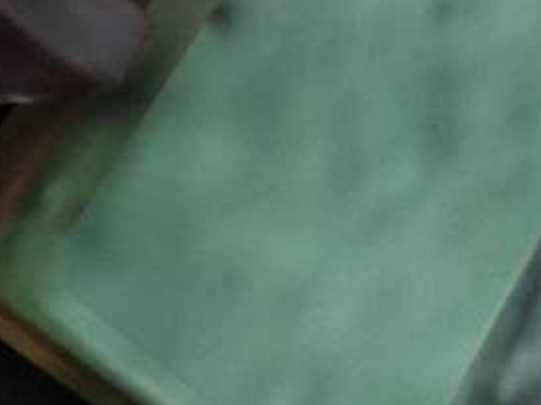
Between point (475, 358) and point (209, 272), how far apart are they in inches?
2.67

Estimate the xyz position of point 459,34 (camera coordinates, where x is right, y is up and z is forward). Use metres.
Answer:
(0.033, 0.030, 0.320)

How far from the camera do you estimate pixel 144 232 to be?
0.280 m

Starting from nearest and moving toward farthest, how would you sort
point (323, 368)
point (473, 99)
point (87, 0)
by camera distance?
point (87, 0) < point (323, 368) < point (473, 99)

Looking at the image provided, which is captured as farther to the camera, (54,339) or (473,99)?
(473,99)

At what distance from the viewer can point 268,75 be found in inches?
11.58

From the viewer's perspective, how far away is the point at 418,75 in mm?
314

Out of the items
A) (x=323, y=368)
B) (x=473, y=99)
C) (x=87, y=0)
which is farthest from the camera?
(x=473, y=99)

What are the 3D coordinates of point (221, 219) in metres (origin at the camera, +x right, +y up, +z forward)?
(-0.008, -0.003, 0.289)

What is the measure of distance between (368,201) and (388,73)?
2.2 cm

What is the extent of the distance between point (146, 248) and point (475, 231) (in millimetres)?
70

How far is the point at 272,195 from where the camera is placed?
29.5cm

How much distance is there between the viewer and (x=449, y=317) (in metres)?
0.319

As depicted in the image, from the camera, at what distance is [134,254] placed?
0.279 meters

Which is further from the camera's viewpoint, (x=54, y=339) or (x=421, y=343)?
(x=421, y=343)

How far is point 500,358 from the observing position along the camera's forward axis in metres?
0.332

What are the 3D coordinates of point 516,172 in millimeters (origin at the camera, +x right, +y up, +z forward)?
(45, 6, 329)

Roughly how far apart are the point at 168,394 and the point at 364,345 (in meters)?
0.040

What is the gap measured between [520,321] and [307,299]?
5.5cm

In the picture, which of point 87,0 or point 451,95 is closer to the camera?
point 87,0

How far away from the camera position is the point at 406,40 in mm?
312

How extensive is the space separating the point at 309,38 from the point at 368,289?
44mm

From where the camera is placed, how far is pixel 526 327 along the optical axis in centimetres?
33.5
